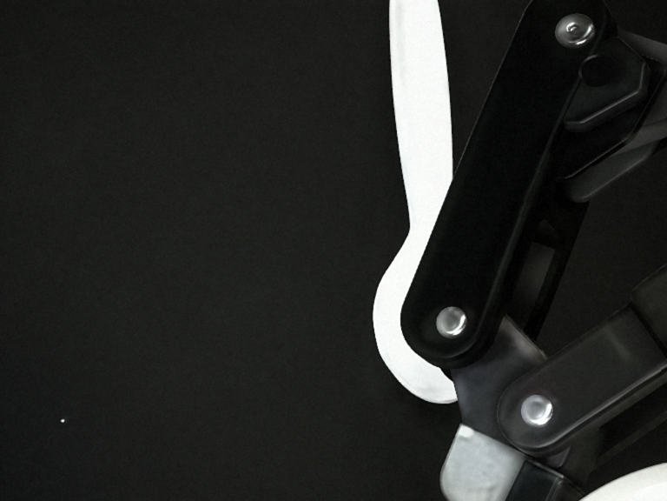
(1) what is distance of the point at [465, 457] to the camera
(Unit: centimeters) No need to be exact. Digits only.
Solution: 36
(2) Checking: how far is the point at [224, 272] from my camera right now? (Unit: centimeters) No need to be exact. Digits only.
Solution: 55
(3) How do the point at [656, 461] and the point at [67, 32] compare, which is closer to the camera?
Solution: point at [656, 461]
(4) Need depth of the point at [655, 389] from the camera. (Unit: centimeters) No need to be exact. Digits only.
Solution: 36
(5) Would you say the point at [10, 190] sits under 40 cm away from the camera?
Solution: no
